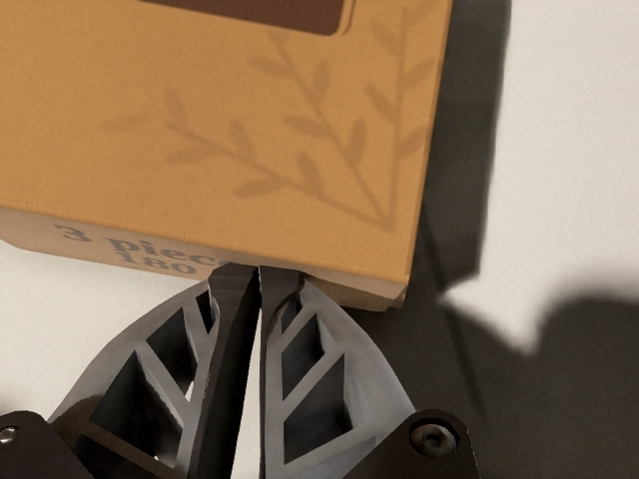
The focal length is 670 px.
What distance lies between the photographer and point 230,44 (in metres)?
0.130

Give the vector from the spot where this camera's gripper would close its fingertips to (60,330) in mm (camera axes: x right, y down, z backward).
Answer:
(-53, 13, -27)

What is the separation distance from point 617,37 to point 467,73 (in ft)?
0.145

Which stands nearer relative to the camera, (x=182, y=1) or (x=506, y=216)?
(x=182, y=1)

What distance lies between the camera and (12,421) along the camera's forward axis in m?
0.079

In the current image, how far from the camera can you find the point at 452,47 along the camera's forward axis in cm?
18.8

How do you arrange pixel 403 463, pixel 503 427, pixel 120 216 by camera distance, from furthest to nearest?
pixel 503 427, pixel 120 216, pixel 403 463

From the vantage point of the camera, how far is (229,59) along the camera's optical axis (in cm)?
13.0

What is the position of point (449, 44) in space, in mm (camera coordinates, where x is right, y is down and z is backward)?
(36, -55, -188)

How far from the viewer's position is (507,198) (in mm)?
177

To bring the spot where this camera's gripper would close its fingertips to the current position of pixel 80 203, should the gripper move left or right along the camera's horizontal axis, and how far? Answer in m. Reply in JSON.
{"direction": "left", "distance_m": 0.031}

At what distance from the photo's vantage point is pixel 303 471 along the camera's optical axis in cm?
8.2

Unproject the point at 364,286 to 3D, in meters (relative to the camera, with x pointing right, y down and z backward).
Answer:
(0.009, 0.009, -0.131)

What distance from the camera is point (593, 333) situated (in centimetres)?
16.9

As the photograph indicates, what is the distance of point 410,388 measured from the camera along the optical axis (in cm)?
16.5

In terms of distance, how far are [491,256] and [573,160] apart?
0.117ft

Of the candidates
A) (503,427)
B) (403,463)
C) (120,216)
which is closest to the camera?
(403,463)

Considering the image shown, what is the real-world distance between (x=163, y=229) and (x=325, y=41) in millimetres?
48

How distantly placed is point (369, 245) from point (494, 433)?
0.232 ft

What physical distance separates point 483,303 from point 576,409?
0.110 ft

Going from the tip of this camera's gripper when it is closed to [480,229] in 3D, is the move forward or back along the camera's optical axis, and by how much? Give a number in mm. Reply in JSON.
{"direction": "forward", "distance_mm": 34}

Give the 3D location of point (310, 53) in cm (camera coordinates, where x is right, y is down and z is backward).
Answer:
(-0.2, -3.6, -13.0)

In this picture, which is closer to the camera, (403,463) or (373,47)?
(403,463)

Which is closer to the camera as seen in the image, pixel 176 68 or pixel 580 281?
pixel 176 68

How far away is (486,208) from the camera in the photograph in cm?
17.6

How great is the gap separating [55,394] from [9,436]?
9.3 cm

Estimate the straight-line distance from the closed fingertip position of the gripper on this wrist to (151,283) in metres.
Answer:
0.043
